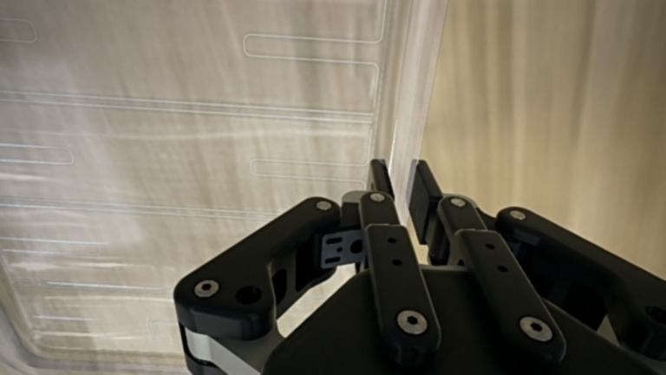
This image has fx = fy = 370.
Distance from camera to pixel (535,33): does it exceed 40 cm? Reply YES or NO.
NO
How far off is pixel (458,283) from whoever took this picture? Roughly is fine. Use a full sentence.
Judging by eye, pixel (458,283) is 9 cm from the camera.
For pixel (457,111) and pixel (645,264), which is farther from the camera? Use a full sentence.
Between pixel (457,111) and pixel (645,264), the more distant from the lens is pixel (645,264).
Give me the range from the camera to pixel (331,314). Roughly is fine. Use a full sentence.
From the lens, pixel (331,314) is about 8 cm away.
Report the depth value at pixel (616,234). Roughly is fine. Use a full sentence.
From where the picture was taken, pixel (616,234) is about 22 cm away.
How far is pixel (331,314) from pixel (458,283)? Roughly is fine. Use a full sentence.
The distance separating pixel (331,314) and pixel (458,283) is roughly 3 cm.
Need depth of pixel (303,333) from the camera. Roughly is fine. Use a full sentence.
From where the picture was taken, pixel (303,333) is about 8 cm away.
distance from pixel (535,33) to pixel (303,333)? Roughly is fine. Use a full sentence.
The distance from pixel (535,33) to pixel (303,333) is 17 cm.
